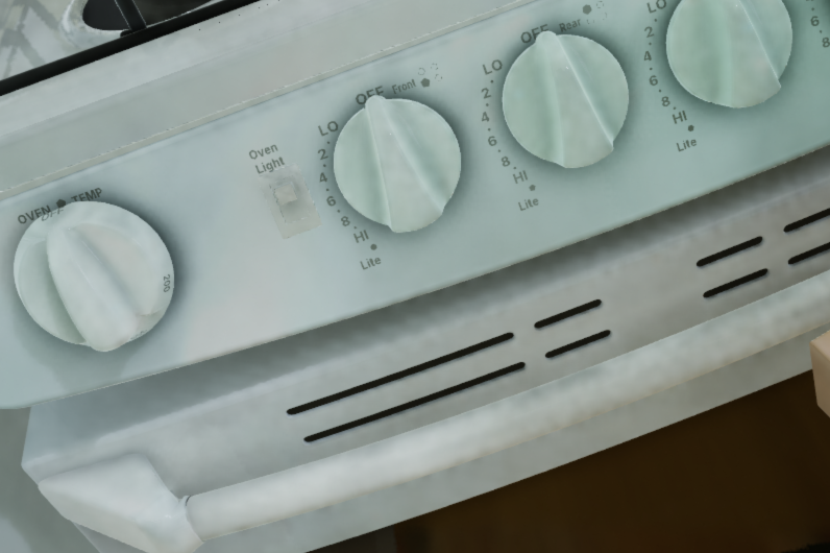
| the knob near (x=76, y=264) width across (mm) | 61 |
| range to the knob near (x=76, y=264) (mm) | 413 |
